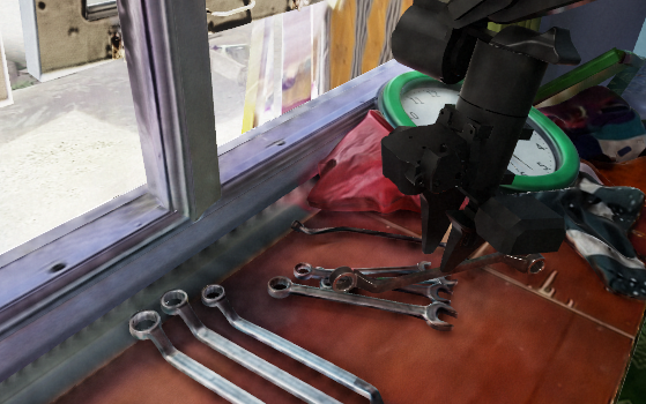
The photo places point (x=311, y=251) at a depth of 548 millimeters.
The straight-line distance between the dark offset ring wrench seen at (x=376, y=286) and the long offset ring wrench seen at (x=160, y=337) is 187 millimeters.
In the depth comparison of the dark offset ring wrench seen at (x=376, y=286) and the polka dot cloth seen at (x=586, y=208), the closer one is the dark offset ring wrench.
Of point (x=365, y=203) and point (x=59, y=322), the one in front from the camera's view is point (x=59, y=322).
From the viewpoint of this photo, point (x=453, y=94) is 770 millimeters away.
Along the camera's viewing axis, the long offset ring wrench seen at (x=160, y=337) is 423 millimeters out.
